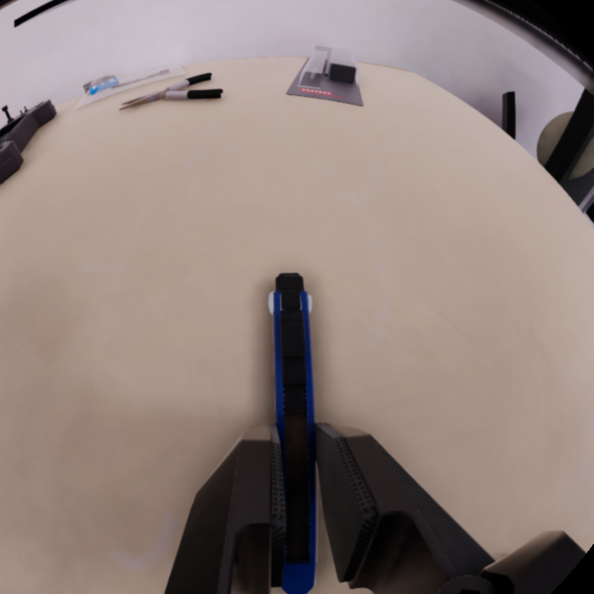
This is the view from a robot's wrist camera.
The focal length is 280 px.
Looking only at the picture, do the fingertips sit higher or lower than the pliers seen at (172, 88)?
The fingertips are lower in the picture.
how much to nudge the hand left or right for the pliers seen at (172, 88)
Should be 12.3 centimeters left.
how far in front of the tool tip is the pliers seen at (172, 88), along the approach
Looks like 19.5 centimeters.
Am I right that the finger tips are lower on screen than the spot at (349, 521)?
No.
